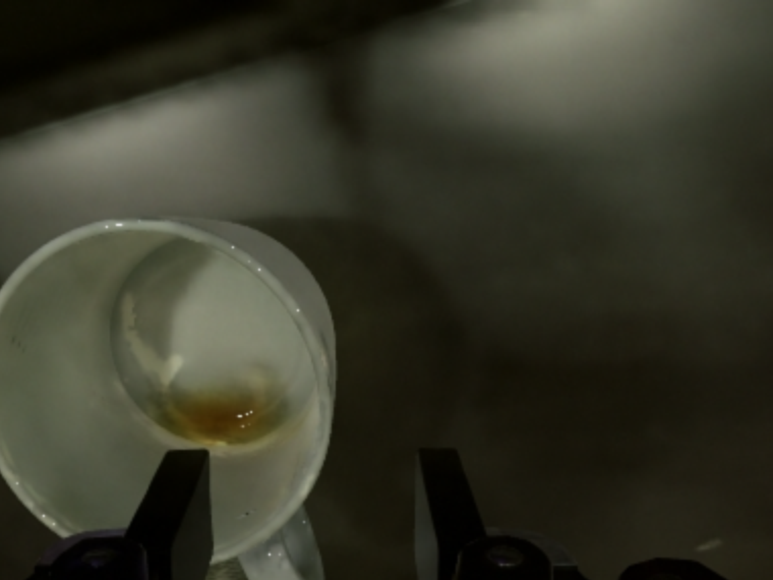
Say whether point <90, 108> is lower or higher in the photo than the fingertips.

higher

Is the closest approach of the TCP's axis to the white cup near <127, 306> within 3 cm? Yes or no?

no

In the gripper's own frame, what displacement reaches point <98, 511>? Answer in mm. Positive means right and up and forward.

[-60, -36, 67]

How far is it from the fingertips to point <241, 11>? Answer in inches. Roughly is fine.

6

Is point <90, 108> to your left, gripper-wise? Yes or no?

yes

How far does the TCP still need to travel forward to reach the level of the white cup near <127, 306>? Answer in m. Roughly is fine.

0.12

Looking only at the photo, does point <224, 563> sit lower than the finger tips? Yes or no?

yes

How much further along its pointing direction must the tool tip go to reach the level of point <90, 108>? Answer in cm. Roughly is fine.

13

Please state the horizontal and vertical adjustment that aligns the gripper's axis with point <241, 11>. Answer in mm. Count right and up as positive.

[-23, 97]

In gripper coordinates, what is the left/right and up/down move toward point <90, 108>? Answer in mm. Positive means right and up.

[-72, 71]

